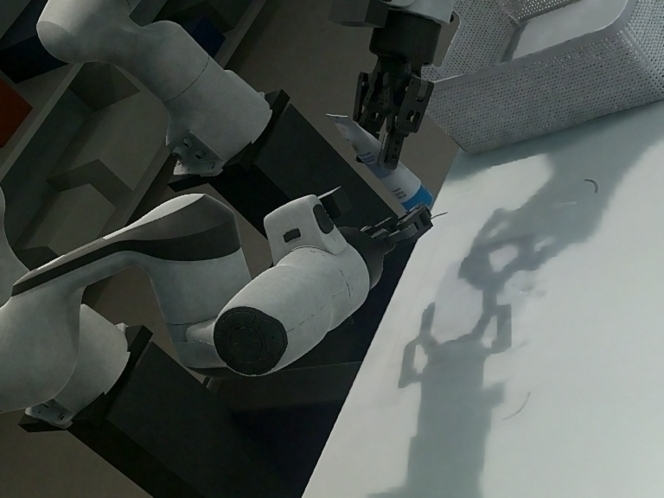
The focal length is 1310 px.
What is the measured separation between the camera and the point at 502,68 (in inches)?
60.09

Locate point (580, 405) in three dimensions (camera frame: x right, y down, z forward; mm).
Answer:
(236, 148, 1241)

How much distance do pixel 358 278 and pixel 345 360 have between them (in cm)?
86.5

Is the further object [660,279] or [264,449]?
[264,449]

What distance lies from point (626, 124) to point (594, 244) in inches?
7.23

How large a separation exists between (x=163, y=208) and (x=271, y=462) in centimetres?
88.7

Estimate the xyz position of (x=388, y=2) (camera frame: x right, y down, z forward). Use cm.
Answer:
(6.2, -26.8, 142.0)

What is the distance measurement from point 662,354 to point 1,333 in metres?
0.662

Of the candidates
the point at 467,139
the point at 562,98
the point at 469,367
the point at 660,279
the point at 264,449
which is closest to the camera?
the point at 660,279

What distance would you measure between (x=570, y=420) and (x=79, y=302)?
1.716 feet

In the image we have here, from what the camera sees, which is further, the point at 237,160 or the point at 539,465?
the point at 237,160

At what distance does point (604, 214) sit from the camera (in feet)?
4.636

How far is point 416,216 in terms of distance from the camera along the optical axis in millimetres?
1393

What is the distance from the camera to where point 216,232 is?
1261mm

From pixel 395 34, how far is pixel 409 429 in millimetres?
431

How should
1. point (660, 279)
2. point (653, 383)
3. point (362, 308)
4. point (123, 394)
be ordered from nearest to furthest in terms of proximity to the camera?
1. point (653, 383)
2. point (660, 279)
3. point (123, 394)
4. point (362, 308)

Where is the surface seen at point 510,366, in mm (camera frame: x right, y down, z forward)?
(184, 121, 1350)

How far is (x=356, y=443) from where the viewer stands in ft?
4.718

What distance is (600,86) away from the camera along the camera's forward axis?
149.5 centimetres

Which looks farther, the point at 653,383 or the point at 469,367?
the point at 469,367

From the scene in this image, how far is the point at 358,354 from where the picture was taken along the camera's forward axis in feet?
7.142

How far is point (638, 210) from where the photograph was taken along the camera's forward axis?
54.30 inches

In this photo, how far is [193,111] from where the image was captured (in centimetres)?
212.3
